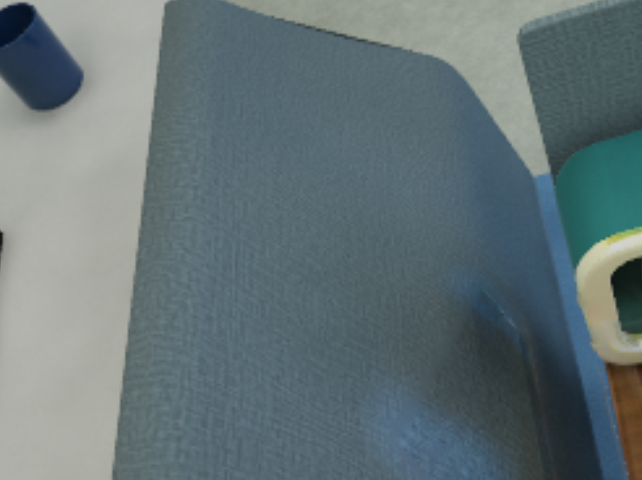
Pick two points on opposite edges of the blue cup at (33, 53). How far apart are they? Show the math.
Real size ≈ 8.0 cm
Opposite edges: (2, 81), (56, 34)
Size in pixels = √((56 − 2)² + (81 − 34)²) = 72 px
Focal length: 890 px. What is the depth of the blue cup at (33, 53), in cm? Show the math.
Distance from the camera = focal length × real size ÷ size in pixels = 890 × 8.0 ÷ 72 = 98.9 cm
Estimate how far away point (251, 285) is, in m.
0.68
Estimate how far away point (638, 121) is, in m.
0.64
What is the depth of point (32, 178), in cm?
98.4
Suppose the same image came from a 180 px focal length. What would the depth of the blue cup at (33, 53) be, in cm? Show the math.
Distance from the camera = focal length × real size ÷ size in pixels = 180 × 8.0 ÷ 72 = 20.0 cm
